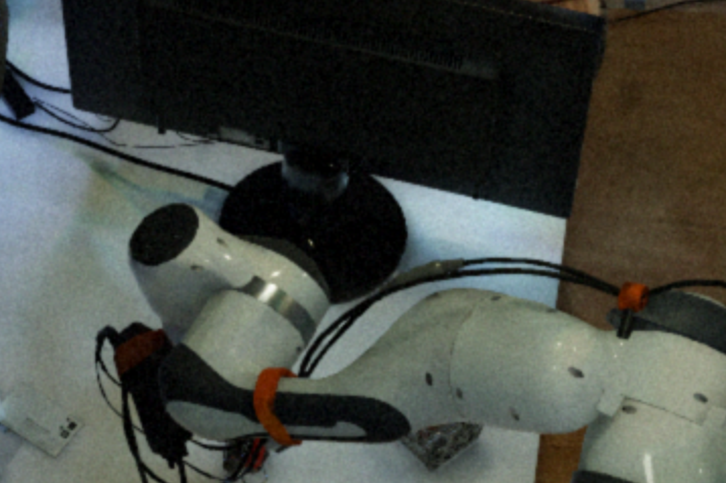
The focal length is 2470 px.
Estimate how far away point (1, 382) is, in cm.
261.1
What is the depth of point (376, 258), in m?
2.73
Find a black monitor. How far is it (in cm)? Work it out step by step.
Location: (134, 57)
Edges: (69, 73), (577, 185)
Apparent span = √((577 − 69)² + (185 − 73)²) = 520 px
Real span ≈ 56.1 cm
Distance from the camera = focal length × real span ÷ apparent span = 2470 × 56.1 ÷ 520 = 266.5 cm
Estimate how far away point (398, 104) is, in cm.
253.2
